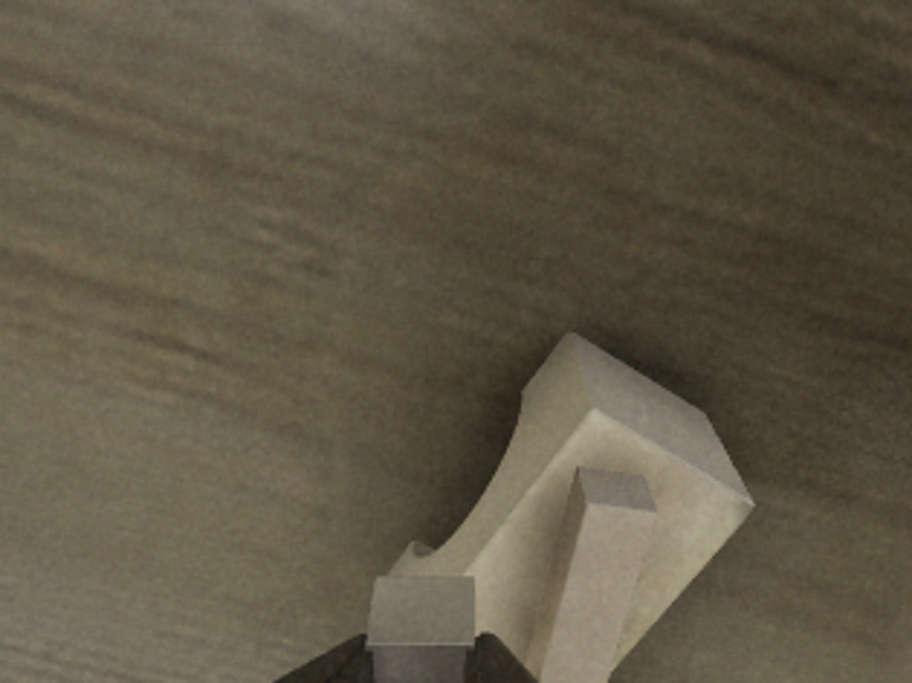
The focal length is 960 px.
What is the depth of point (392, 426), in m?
0.16
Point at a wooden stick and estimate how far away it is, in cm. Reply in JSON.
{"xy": [597, 545], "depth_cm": 12.4}
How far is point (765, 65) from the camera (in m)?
0.14
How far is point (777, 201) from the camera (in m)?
0.15
